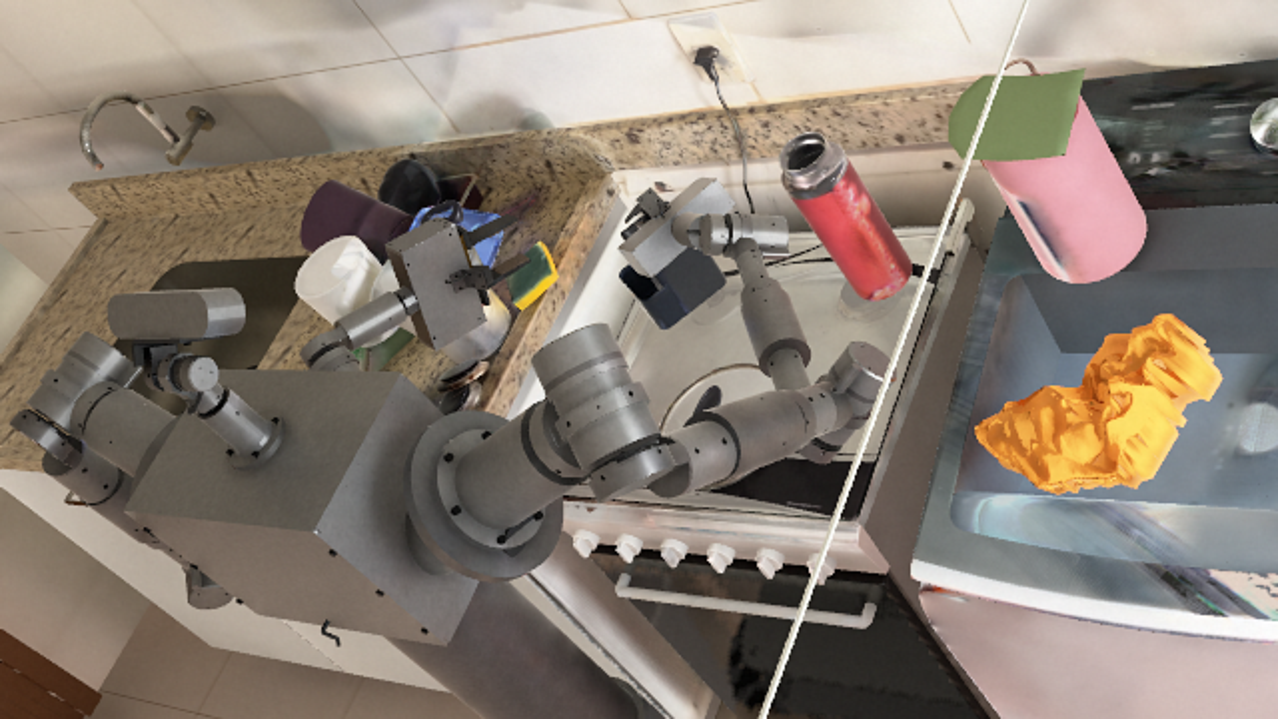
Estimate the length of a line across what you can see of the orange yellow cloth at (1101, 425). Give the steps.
Physical span: about 22.3 cm
Edges: (1024, 476), (1208, 355)
Apparent span = sqrt((1208 - 1024)^2 + (476 - 355)^2) = 220 px
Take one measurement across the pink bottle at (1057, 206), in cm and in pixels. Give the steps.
Physical span: about 12.2 cm
Edges: (1020, 228), (1121, 171)
Apparent span = sqrt((1121 - 1020)^2 + (228 - 171)^2) = 116 px
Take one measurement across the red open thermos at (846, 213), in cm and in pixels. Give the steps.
Physical span: about 8.6 cm
Edges: (815, 233), (872, 198)
Apparent span = sqrt((872 - 815)^2 + (233 - 198)^2) = 67 px
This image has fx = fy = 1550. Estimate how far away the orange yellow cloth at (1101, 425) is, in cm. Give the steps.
Depth = focal length * physical span / apparent span = 1550 * 22.3 / 220 = 157.1 cm
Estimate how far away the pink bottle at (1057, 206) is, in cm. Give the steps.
Depth = focal length * physical span / apparent span = 1550 * 12.2 / 116 = 163.0 cm
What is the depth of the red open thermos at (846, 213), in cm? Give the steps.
Depth = focal length * physical span / apparent span = 1550 * 8.6 / 67 = 199.0 cm
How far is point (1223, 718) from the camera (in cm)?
165.4
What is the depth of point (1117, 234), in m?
1.690
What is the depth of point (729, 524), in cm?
201.8
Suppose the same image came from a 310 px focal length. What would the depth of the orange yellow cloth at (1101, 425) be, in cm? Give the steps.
Depth = focal length * physical span / apparent span = 310 * 22.3 / 220 = 31.4 cm
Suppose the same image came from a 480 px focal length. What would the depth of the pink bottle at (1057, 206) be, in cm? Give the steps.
Depth = focal length * physical span / apparent span = 480 * 12.2 / 116 = 50.5 cm
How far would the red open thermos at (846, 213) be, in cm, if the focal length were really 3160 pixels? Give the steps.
Depth = focal length * physical span / apparent span = 3160 * 8.6 / 67 = 405.6 cm
